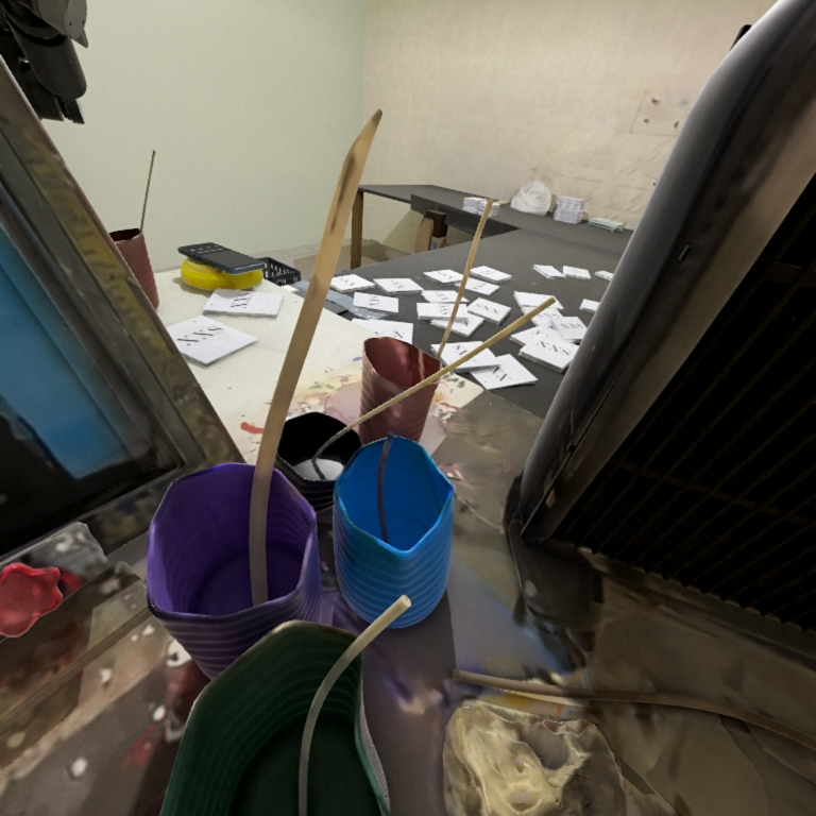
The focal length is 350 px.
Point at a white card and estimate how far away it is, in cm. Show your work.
Location: (372, 301)
Edge pixels: (353, 300), (398, 307)
Span in the image = sqrt((398 - 353)^2 + (307 - 300)^2) = 46 px
True span: about 10.8 cm
Distance = focal length * true span / span in the image = 350 * 10.8 / 46 = 82.2 cm
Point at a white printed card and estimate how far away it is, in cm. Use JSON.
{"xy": [192, 337], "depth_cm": 48.2}
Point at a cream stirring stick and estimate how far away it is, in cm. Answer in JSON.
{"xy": [327, 682], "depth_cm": 13.0}
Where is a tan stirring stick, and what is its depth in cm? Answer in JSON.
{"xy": [468, 268], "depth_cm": 34.1}
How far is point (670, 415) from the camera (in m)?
0.274
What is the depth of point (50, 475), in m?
0.231
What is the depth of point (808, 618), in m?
0.246
